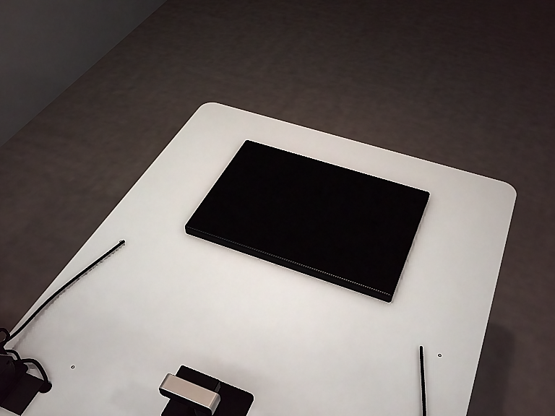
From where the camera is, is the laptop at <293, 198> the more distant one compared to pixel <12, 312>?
No

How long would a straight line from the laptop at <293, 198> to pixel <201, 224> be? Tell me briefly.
Looks like 175 millimetres.

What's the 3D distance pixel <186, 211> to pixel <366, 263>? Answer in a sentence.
It's about 345 millimetres.

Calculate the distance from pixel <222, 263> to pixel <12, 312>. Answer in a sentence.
I get 1132 millimetres.

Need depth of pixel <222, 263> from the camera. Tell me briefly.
1070 millimetres, roughly.

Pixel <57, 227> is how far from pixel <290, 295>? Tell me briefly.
1394 millimetres

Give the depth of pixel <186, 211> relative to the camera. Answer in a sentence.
It's 1153 millimetres away.

